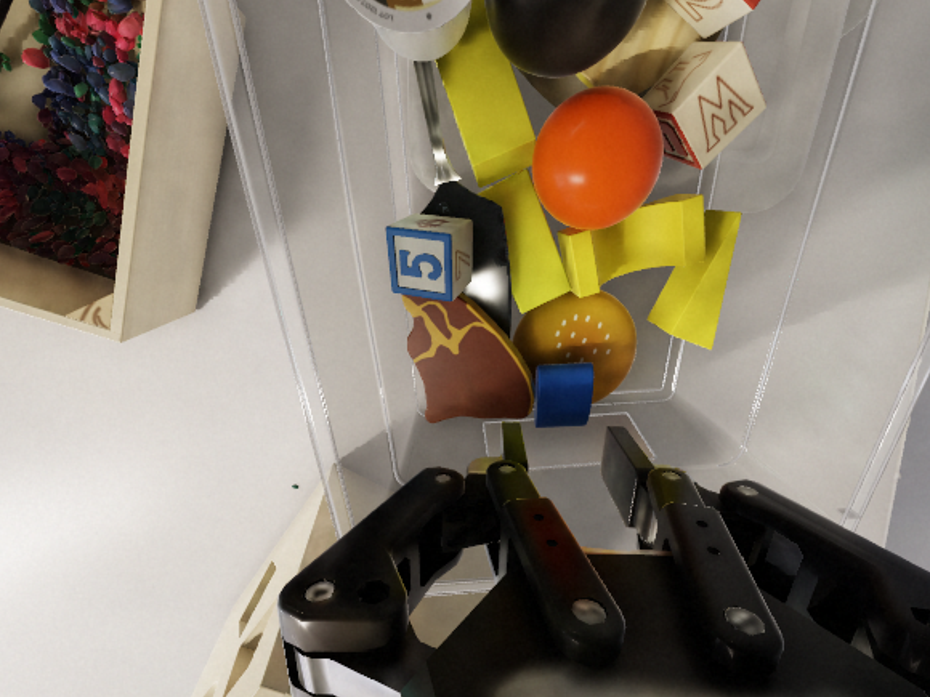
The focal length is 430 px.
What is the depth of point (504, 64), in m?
0.174
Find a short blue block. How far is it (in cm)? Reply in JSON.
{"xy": [563, 393], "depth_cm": 22.2}
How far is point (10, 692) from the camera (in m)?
0.313
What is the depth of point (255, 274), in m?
0.221
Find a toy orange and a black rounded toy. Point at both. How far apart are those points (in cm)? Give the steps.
Toy orange: at (584, 151), depth ≈ 16.1 cm
Black rounded toy: at (578, 12), depth ≈ 14.0 cm
Gap across the image ≈ 3.4 cm
Depth gap = 16.1 - 14.0 = 2.1 cm
Total distance = √(gap across the image² + depth gap²) = √(3.4² + 2.1²) = 4.0 cm
